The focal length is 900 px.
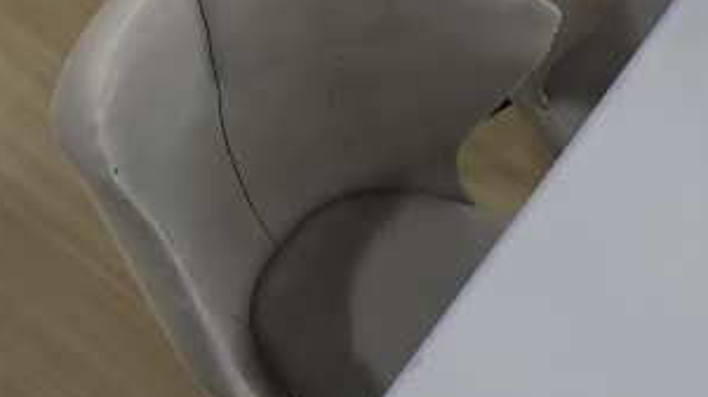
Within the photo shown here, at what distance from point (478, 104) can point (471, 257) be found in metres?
0.228

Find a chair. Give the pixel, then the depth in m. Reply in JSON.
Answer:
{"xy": [203, 92], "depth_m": 0.683}

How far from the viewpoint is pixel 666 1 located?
44.31 inches

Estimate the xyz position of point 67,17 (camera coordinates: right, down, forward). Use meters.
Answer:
(-0.477, -0.305, 1.566)

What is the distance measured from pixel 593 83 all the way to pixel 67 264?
853 mm

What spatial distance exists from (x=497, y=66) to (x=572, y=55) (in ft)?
1.157

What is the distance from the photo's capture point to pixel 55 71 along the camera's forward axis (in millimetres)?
1537

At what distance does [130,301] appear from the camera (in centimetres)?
143.5

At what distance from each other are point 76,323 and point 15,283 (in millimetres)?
111

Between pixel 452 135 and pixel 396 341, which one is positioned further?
pixel 396 341

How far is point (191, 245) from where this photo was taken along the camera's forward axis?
79.5 centimetres

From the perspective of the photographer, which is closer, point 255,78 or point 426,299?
point 255,78

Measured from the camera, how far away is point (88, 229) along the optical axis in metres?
1.464

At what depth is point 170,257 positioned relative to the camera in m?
0.547

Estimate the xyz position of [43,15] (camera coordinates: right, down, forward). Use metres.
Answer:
(-0.514, -0.308, 1.565)

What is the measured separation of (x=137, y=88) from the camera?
607 millimetres

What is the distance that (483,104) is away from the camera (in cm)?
84.2

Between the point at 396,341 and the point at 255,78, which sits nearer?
the point at 255,78
